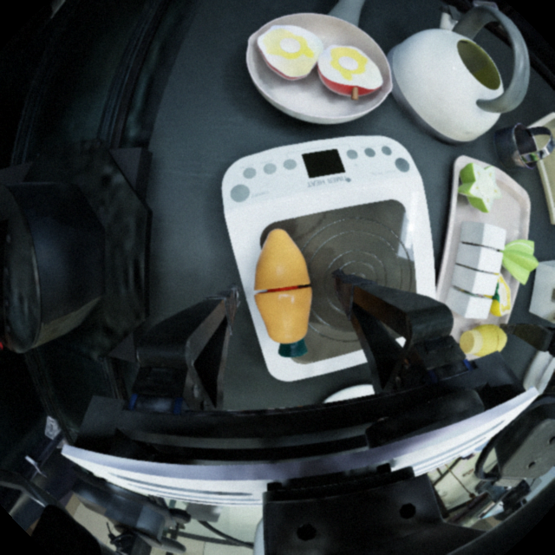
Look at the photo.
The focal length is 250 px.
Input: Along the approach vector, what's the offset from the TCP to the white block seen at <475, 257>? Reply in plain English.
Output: The white block seen at <475, 257> is 0.023 meters ahead.
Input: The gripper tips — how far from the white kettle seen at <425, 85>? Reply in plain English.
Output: Estimated at 0.200 meters.
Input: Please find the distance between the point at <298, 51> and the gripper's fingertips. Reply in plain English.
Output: 0.184 meters.
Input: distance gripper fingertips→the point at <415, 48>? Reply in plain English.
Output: About 0.227 meters from the point at <415, 48>.
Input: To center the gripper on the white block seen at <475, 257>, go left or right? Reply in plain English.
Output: I'm going with right.
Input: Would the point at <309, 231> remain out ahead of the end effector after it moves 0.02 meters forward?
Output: Yes
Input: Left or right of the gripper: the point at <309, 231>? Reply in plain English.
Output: Easy: right.
